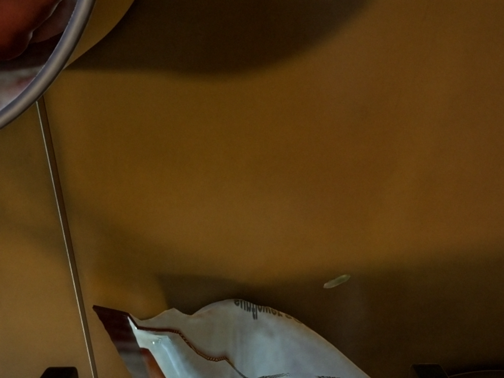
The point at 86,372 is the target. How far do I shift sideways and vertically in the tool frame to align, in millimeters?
Left by 51mm, down by 10mm.

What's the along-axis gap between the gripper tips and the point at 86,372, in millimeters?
5mm.

